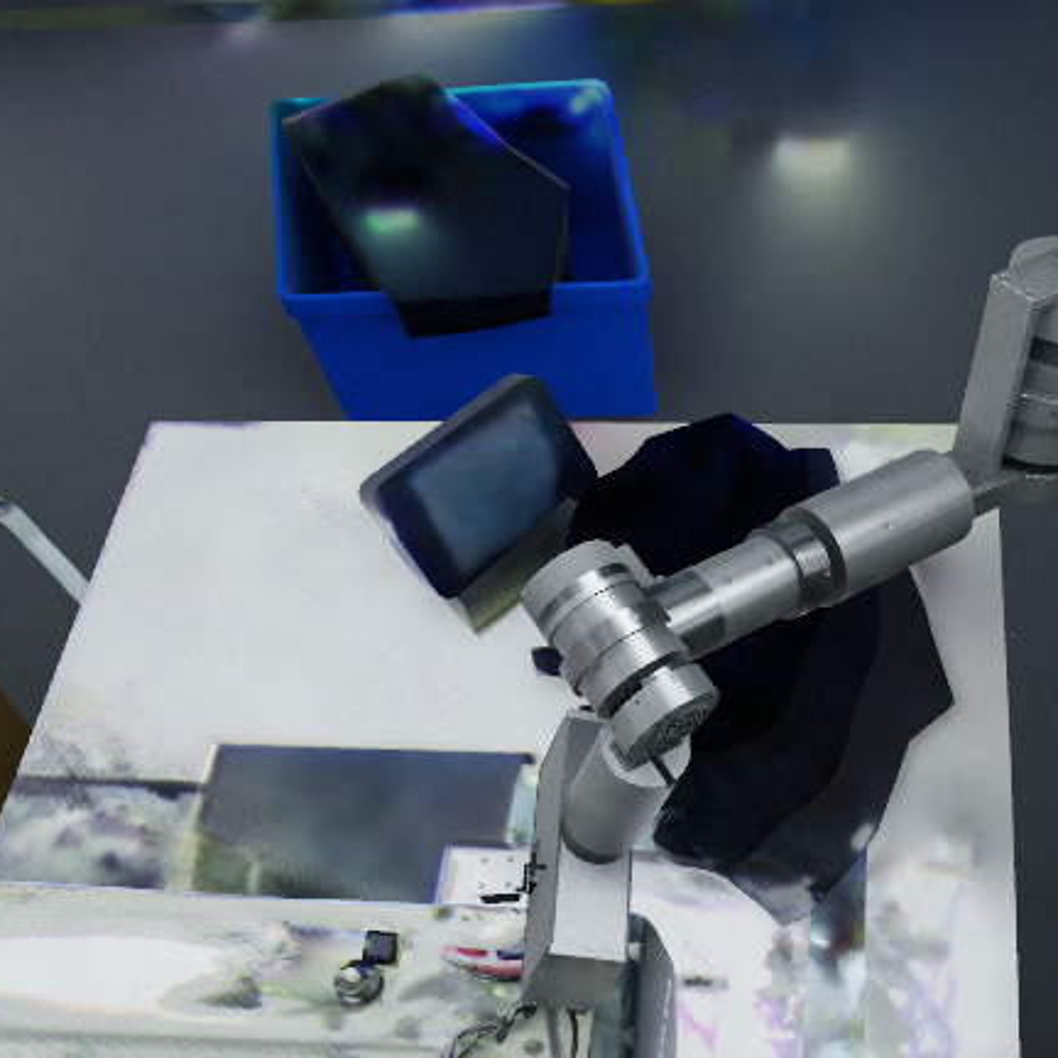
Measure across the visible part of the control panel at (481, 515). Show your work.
Physical span ~ 21.7 cm
Opposite edges: (409, 568), (580, 443)
Span in the image = sqrt((580 - 409)**2 + (568 - 443)**2) = 212 px
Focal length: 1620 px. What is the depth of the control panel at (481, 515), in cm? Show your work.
Distance from the camera = focal length * physical span / span in the image = 1620 * 21.7 / 212 = 165.8 cm
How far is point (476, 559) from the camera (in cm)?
159.1
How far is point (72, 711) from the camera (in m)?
1.600
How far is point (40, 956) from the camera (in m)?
1.120
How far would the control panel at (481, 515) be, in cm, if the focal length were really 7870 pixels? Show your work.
Distance from the camera = focal length * physical span / span in the image = 7870 * 21.7 / 212 = 805.6 cm
